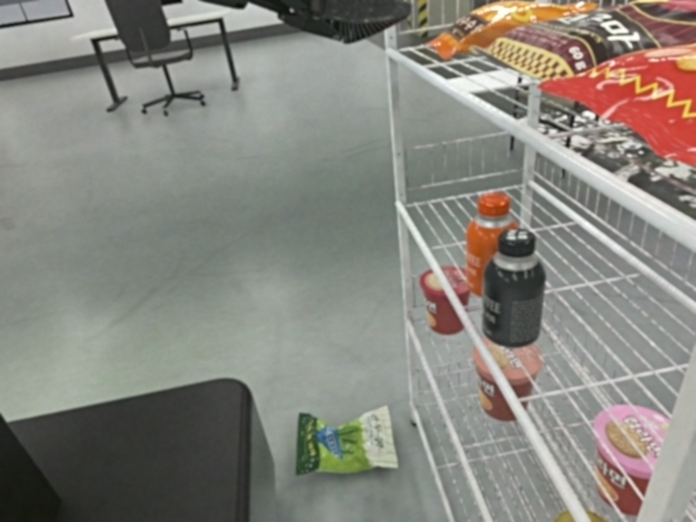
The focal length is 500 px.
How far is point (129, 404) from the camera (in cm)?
95.9
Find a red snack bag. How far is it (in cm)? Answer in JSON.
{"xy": [670, 109], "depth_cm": 25.5}
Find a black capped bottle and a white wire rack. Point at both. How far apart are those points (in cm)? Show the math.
Black capped bottle: at (516, 247), depth ~ 49.8 cm
White wire rack: at (662, 492), depth ~ 27.4 cm
Offset across the image ~ 14.1 cm
Depth offset = 49.8 - 27.4 = 22.4 cm
Distance = sqrt(offset across the image**2 + depth offset**2) = sqrt(14.1**2 + 22.4**2) = 26.5 cm
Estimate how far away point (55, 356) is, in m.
1.650
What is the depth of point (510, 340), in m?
0.541
